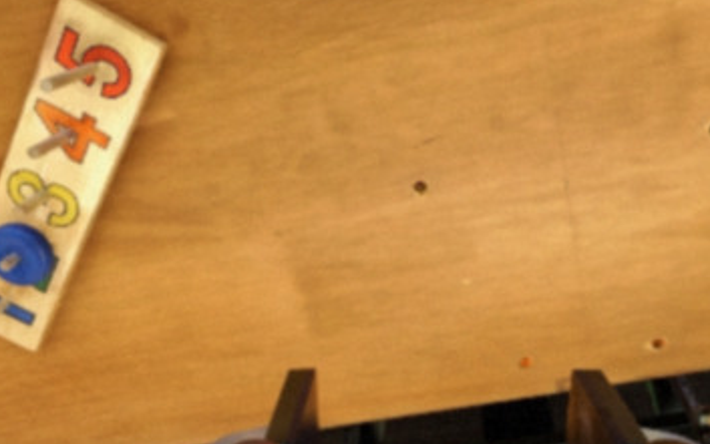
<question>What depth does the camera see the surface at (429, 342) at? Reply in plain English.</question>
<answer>From where the picture was taken, the surface at (429, 342) is about 43.1 centimeters away.</answer>
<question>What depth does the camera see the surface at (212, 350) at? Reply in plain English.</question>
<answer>From where the picture was taken, the surface at (212, 350) is about 45.2 centimeters away.</answer>
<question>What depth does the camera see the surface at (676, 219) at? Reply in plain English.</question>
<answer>From where the picture was taken, the surface at (676, 219) is about 38.4 centimeters away.</answer>
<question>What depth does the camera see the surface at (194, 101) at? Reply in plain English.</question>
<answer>From where the picture was taken, the surface at (194, 101) is about 39.1 centimeters away.</answer>
